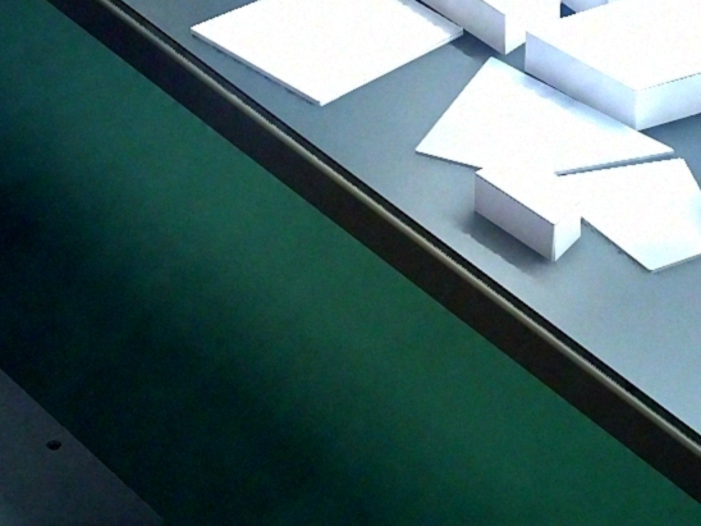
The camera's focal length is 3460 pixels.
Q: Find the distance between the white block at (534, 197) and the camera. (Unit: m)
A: approximately 1.67 m
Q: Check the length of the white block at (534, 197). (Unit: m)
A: approximately 0.06 m
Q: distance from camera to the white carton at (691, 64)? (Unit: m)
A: approximately 1.77 m
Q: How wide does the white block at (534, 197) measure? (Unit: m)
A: approximately 0.04 m
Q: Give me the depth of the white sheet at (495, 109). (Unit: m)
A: approximately 1.77 m
